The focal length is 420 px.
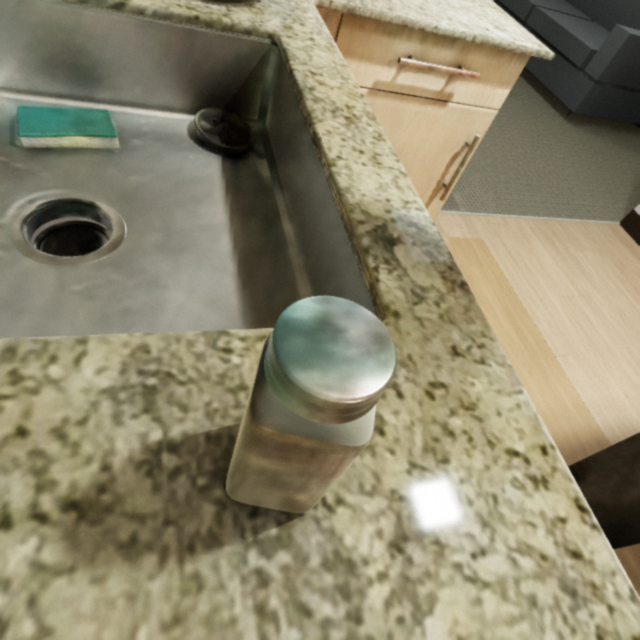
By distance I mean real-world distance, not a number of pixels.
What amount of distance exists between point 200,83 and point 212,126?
0.198 ft

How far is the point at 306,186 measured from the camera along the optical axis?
496mm

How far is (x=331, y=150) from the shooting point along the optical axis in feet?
1.45

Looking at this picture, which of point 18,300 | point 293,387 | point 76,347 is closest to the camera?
point 293,387

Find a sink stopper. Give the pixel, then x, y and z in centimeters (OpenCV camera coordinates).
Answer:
[212, 129], at (-16.3, -29.0, 63.5)

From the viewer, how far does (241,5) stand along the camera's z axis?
62.7 cm

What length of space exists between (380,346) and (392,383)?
0.467ft

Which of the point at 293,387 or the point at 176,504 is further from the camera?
the point at 176,504

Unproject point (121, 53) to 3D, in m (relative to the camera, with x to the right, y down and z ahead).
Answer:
(-0.274, -0.368, 0.576)

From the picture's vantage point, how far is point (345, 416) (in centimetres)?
13.9

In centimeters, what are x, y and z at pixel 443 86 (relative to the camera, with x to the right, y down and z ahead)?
(28.4, -53.7, 96.1)

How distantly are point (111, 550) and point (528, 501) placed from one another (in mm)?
229

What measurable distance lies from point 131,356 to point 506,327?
5.235ft

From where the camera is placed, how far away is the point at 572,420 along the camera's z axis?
1410 mm

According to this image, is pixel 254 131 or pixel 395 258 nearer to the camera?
pixel 395 258

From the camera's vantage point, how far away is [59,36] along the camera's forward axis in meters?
0.55

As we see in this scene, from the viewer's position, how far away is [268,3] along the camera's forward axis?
2.168 feet

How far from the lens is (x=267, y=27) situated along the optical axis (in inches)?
23.63

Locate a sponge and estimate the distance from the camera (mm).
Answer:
(80,130), 542 mm
